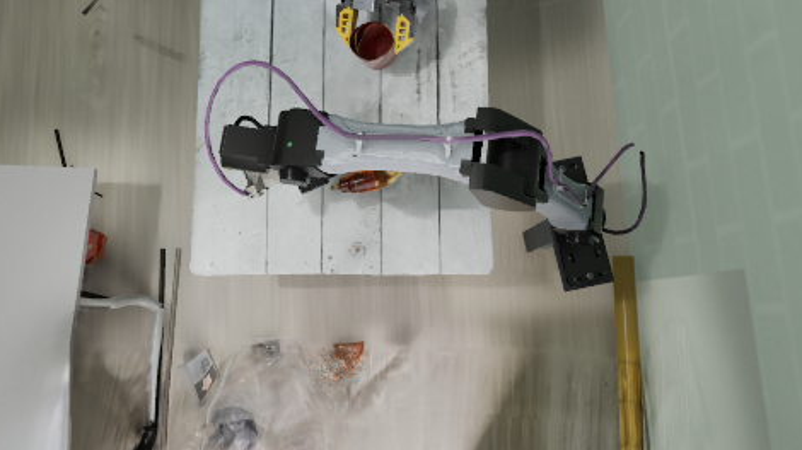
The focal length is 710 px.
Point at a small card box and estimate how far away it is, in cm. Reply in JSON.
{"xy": [202, 372], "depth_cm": 138.0}
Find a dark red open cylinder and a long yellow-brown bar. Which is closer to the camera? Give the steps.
Dark red open cylinder: at (364, 40), depth ≈ 117.4 cm
Long yellow-brown bar: at (621, 309), depth ≈ 139.9 cm
Depths: 117.4 < 139.9
Closer to the camera: dark red open cylinder
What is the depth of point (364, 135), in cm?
78.0
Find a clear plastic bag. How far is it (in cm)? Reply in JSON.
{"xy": [270, 418], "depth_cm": 132.0}
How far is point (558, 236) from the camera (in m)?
1.138
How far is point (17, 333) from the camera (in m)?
1.185
